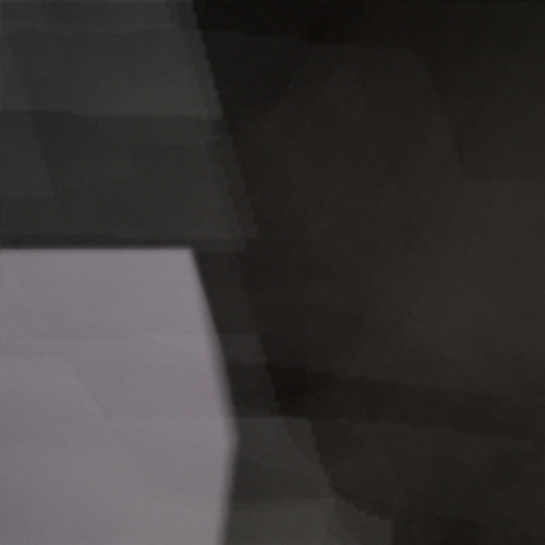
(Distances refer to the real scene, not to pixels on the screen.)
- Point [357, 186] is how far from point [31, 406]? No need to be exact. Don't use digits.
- two centimetres
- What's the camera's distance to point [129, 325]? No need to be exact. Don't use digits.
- two centimetres
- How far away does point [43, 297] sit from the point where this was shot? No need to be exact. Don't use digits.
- two centimetres
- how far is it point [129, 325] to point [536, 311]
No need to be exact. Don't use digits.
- two centimetres
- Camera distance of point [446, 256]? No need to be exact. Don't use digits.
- two centimetres
